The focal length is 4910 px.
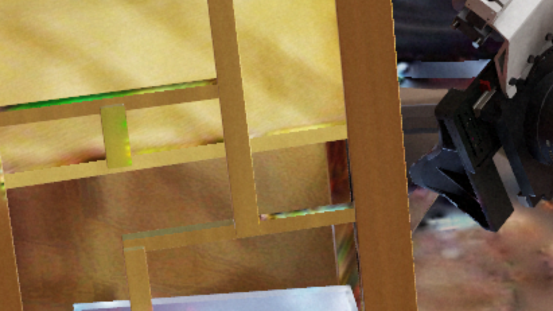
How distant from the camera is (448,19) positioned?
145.77 inches

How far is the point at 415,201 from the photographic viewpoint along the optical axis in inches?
151.36

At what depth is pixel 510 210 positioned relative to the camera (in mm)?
2957

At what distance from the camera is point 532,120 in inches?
114.43

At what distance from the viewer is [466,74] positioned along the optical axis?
365.7 cm

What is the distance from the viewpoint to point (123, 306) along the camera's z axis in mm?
3186
